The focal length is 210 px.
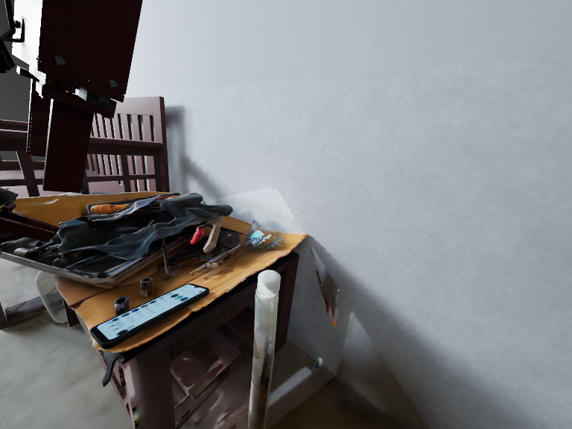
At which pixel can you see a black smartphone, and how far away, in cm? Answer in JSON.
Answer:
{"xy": [129, 325], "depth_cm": 30.1}

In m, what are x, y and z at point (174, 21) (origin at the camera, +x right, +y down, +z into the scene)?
(-0.467, -0.807, 0.866)

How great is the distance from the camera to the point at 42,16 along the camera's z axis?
0.12 m

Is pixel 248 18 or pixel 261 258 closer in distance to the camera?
pixel 261 258

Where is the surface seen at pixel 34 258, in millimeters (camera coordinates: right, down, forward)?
(-559, 99, 460)

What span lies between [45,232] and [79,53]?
0.45m

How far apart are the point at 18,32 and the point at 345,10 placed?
0.58m

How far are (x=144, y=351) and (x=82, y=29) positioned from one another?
0.40 metres

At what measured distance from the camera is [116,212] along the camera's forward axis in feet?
2.23

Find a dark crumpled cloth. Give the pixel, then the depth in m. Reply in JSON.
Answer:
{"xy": [190, 212], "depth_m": 0.607}

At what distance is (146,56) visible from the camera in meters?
1.05

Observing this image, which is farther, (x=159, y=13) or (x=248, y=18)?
(x=159, y=13)

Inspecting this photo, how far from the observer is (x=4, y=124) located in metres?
1.35

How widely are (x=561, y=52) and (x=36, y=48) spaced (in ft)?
2.06

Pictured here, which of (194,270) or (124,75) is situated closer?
(124,75)

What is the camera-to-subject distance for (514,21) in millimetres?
341

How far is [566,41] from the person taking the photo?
316mm

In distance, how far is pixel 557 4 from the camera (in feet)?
1.03

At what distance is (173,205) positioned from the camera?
60.6 cm
